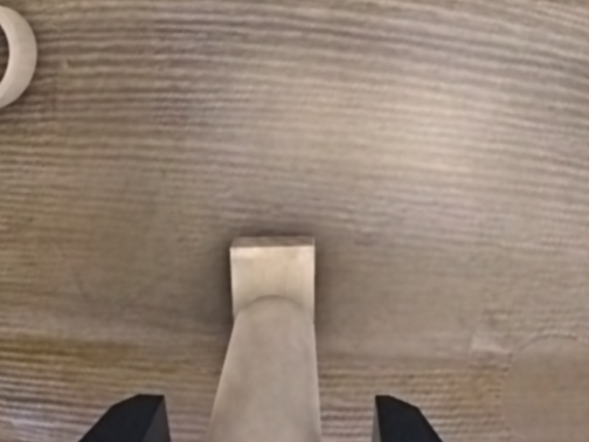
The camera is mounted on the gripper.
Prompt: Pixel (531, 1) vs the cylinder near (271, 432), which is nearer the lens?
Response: the cylinder near (271, 432)

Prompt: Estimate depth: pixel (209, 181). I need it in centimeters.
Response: around 20.2 cm

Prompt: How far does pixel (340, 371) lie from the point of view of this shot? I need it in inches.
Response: around 8.6 in

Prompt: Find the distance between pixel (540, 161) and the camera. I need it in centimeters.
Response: around 19.8 cm

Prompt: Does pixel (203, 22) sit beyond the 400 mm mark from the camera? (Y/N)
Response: N

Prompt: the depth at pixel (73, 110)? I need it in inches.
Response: around 7.7 in

